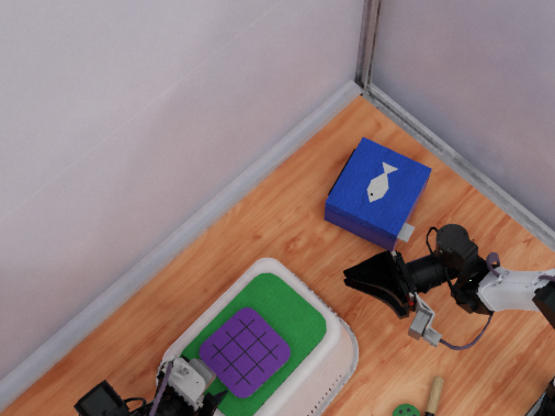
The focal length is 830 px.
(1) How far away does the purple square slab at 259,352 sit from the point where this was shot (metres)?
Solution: 1.39
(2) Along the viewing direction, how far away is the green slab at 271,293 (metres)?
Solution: 1.44
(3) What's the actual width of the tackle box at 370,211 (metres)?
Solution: 0.16
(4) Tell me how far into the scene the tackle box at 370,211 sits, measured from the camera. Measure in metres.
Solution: 1.63
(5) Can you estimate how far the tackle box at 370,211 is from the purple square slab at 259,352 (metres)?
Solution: 0.38
